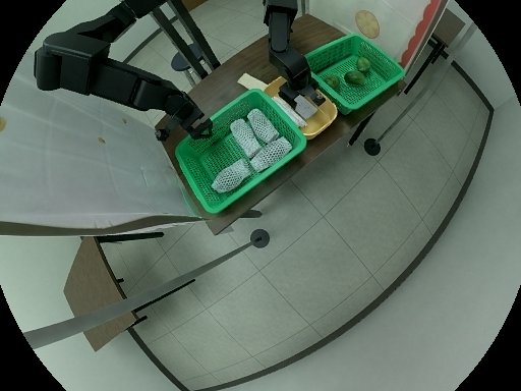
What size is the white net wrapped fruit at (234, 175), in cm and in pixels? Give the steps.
Actual size ~ 13.2 cm
Opposite edges: (213, 188), (249, 166)
Size in pixels = sqrt((249 - 213)**2 + (188 - 166)**2) = 42 px
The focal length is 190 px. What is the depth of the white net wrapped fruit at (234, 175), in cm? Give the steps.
Distance = focal length * actual size / size in pixels = 190 * 13.2 / 42 = 59.7 cm
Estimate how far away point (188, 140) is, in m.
0.562
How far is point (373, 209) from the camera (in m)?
1.195
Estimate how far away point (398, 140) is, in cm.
119.9
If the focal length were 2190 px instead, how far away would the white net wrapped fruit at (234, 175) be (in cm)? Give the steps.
Distance = focal length * actual size / size in pixels = 2190 * 13.2 / 42 = 688.3 cm
